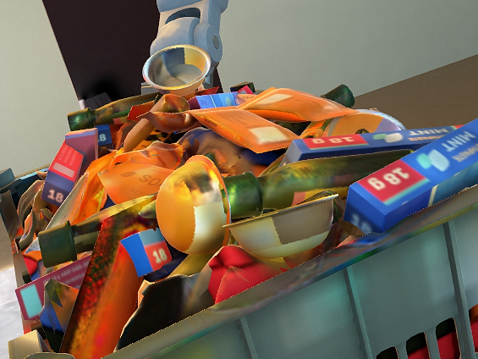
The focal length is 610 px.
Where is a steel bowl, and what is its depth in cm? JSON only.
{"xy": [178, 71], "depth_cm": 52.9}
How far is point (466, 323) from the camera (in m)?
0.293
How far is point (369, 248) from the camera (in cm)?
26.7
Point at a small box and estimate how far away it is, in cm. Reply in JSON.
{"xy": [58, 191], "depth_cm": 44.2}
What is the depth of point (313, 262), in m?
0.271
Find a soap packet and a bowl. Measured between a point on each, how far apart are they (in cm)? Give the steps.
Soap packet: at (273, 135), depth ~ 39.1 cm
Bowl: at (309, 222), depth ~ 26.1 cm
Difference in the image plane ~ 5.3 cm
Depth difference = 39.1 - 26.1 = 13.0 cm
Straight-line distance = sqrt(difference in the image plane**2 + depth difference**2) = sqrt(5.3**2 + 13.0**2) = 14.0 cm
